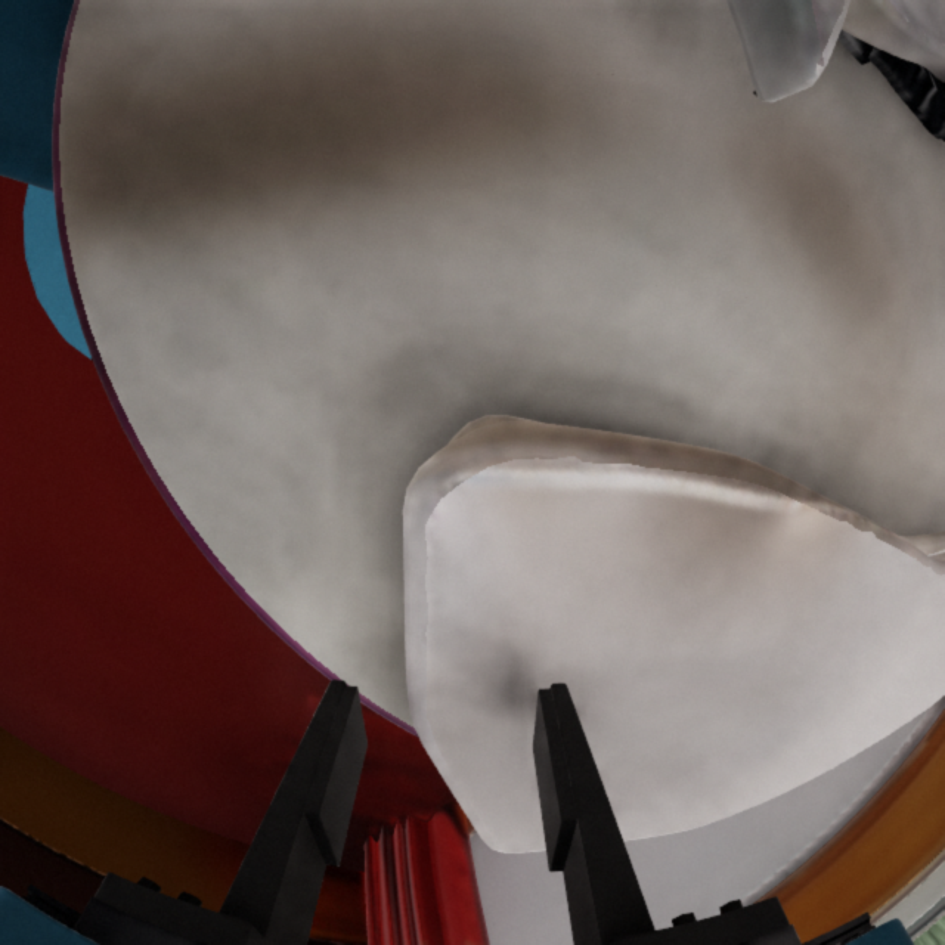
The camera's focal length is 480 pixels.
Question: Which way must you shift to be aligned with pixel (612,739): left or right?
Answer: right

Question: What's the vertical misalignment between the gripper heading and pixel (612,739), seen in the wrist cam? Roughly is fine. Say it as you would aloud.
Answer: one inch down

Question: Give me the side offset to pixel (923,514), measured from the fingertips. Roughly is fine. Say it as you would aloud.
Answer: ten inches right

Question: Follow the gripper's pointing line: does it get within 1.7 inches of pixel (381,622)? Return a boolean.
Answer: true

Question: Along the line the hand is pointing, how far ahead of the fingertips does pixel (923,514) lie? Roughly is fine. Say it as you would aloud.
Answer: three inches

